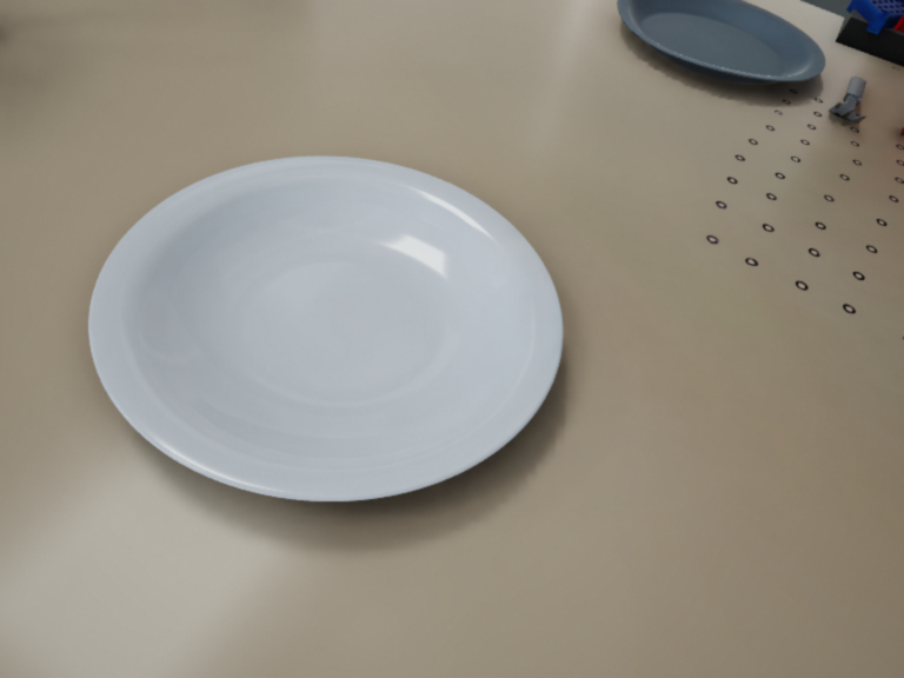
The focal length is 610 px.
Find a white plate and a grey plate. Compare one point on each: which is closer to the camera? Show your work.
White plate: at (210, 304), depth ≈ 23.4 cm
Grey plate: at (772, 52), depth ≈ 50.1 cm
Comparison: 23.4 < 50.1
Answer: white plate
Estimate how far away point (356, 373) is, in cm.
22.8
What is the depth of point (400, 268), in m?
0.27
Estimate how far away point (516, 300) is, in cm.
24.5
